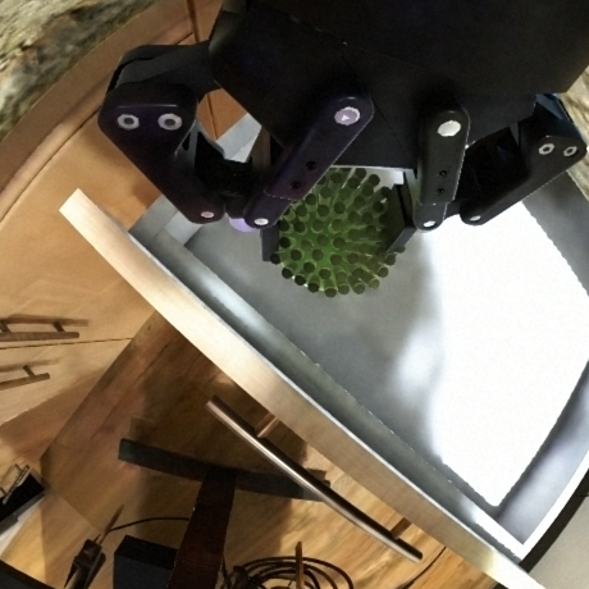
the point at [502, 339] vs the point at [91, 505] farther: The point at [91, 505].
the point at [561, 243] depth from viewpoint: 285 mm.
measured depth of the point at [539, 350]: 270 mm.
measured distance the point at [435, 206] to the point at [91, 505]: 1245 mm.
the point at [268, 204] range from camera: 107 mm.
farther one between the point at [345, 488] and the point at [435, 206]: The point at [345, 488].
